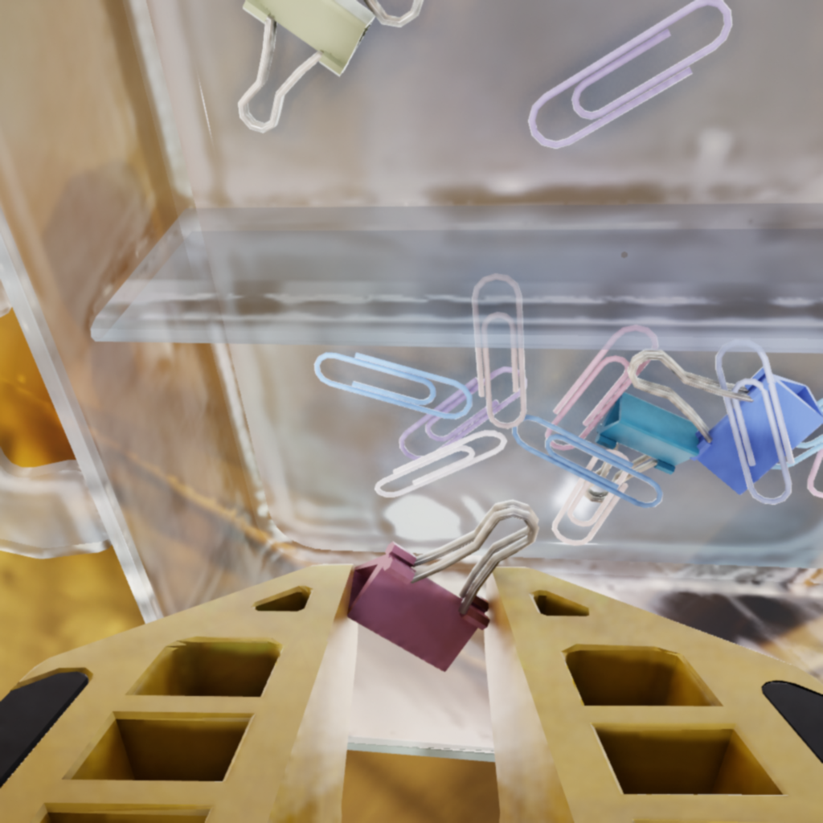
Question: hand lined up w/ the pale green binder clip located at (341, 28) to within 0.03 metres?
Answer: No.

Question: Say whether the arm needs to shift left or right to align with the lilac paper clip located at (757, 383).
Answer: Right.

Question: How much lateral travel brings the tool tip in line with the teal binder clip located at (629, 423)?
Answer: Right 3.5 centimetres.

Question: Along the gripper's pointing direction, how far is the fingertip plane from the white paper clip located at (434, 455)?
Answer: 4.7 centimetres.

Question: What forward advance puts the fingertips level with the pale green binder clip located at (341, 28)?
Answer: 4.3 centimetres.

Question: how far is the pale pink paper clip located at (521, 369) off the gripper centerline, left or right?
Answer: Right 1.7 centimetres.

